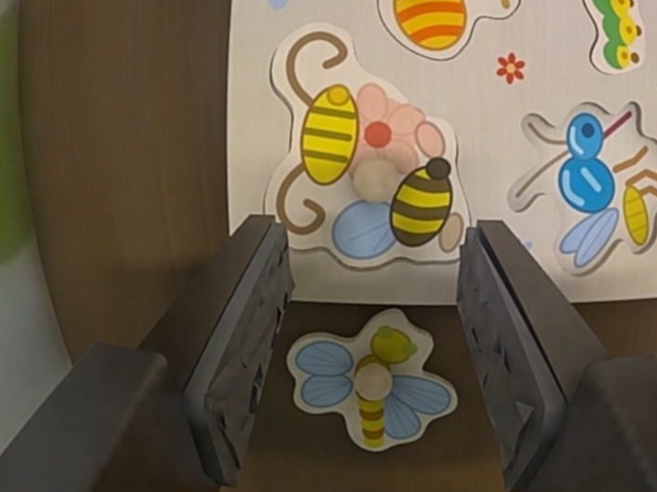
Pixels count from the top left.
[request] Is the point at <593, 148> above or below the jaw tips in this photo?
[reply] above
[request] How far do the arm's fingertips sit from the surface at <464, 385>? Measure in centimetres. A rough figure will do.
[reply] 10 cm
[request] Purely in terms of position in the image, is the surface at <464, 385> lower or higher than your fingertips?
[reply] lower
